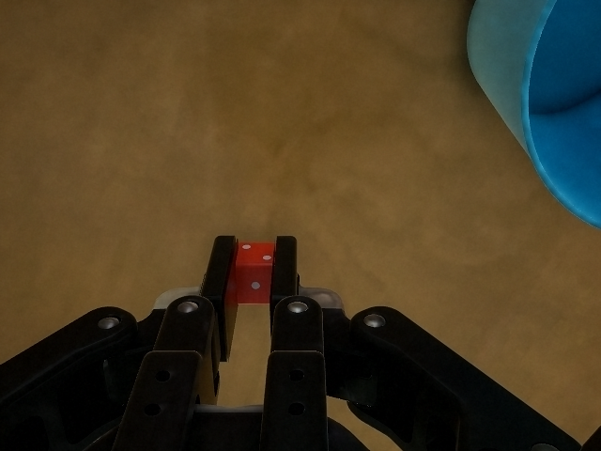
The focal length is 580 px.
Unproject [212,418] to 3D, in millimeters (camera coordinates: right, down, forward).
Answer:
(-17, 38, 114)

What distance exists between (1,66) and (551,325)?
0.762 ft

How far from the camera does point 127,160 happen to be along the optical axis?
21.3 cm

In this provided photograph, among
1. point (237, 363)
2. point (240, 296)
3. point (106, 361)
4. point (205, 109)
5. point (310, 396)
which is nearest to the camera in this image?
point (310, 396)

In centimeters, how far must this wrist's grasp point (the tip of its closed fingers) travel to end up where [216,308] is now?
3.9

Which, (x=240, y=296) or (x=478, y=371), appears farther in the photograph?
(x=240, y=296)

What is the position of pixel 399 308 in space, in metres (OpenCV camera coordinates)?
(0.041, 0.034, 0.239)

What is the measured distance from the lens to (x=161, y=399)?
10.9 centimetres

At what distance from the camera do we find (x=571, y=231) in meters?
0.224

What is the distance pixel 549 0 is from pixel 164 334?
0.107 metres

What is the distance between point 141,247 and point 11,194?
2.02 inches

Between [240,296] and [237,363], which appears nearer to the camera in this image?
[240,296]

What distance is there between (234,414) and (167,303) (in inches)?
1.90

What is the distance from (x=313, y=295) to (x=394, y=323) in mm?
28

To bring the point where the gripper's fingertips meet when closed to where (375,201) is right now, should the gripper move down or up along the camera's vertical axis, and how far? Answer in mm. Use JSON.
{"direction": "up", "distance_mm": 21}

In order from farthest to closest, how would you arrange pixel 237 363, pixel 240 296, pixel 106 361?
1. pixel 237 363
2. pixel 240 296
3. pixel 106 361

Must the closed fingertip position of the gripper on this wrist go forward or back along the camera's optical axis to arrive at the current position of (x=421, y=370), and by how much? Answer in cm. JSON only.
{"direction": "back", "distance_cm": 6.6}

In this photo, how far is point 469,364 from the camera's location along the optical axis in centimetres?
12.4

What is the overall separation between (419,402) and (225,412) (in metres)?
0.041

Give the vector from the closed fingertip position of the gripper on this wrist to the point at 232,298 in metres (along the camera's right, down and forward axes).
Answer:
(-0.006, 0.009, -0.019)

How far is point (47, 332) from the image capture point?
244mm

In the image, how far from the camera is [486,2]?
6.70 inches

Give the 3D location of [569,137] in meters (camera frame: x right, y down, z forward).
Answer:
(0.086, -0.028, 0.186)

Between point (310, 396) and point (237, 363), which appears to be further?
point (237, 363)

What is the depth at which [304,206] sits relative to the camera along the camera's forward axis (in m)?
0.220

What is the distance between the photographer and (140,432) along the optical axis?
0.102m

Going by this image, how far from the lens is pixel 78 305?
23.9cm
